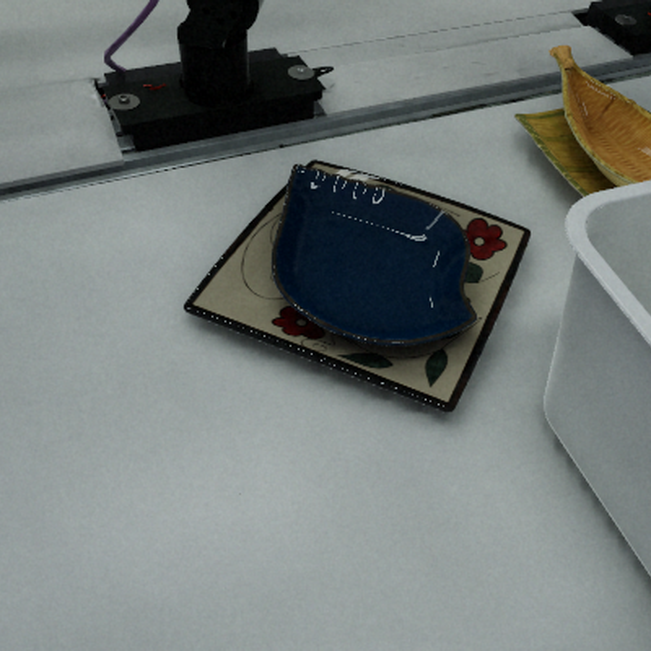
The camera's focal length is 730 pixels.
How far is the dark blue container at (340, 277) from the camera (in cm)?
56.2
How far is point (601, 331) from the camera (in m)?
0.401
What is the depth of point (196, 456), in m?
0.470
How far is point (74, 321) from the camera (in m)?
0.533
